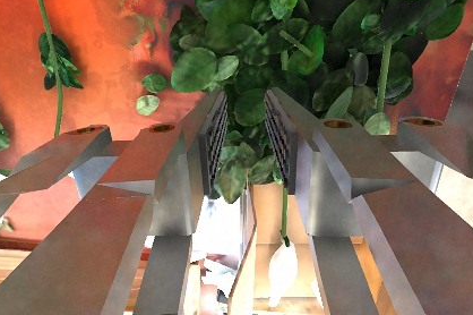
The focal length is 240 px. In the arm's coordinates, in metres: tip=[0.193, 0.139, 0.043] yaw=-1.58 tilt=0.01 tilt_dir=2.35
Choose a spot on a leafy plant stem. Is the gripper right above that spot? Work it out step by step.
Leafy plant stem: pixel (56, 53)
Going straight down, the gripper lands at: (245, 80)
Offset right in the picture ≈ -0.236 m
Offset up in the picture ≈ 0.035 m
Picture right, in the arm's axes = (cos(yaw), sin(yaw)) = (cos(-1.58), sin(-1.58)) = (-0.009, -1.000)
Picture up, in the arm's axes = (-sin(yaw), cos(yaw)) = (1.000, -0.009)
Move = offset right × picture right + offset up × picture up = -0.236 × (-0.009, -1.000) + 0.035 × (1.000, -0.009) = (0.037, 0.236) m
Goal = tip + move = (0.193, 0.139) + (0.037, 0.236) = (0.230, 0.375) m
Distance to move = √(0.037² + 0.236²) = 0.239 m
Lined up (within 0.02 m)? 0.239 ≥ 0.02, so no
